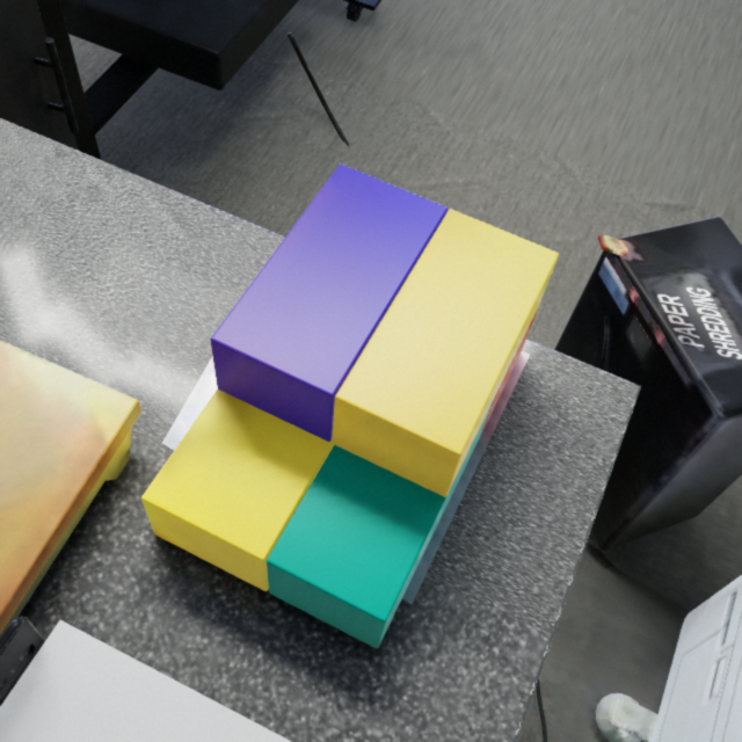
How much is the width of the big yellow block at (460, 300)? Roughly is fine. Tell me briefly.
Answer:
Best guess: 9 cm.
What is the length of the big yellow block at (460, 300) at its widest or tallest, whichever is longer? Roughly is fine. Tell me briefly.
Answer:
That's around 20 cm.
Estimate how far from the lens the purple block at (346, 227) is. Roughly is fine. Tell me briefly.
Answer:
I'd say 64 cm.
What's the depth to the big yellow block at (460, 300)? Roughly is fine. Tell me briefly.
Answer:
I'd estimate 61 cm.
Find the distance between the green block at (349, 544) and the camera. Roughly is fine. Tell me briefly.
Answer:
It's about 58 cm away.
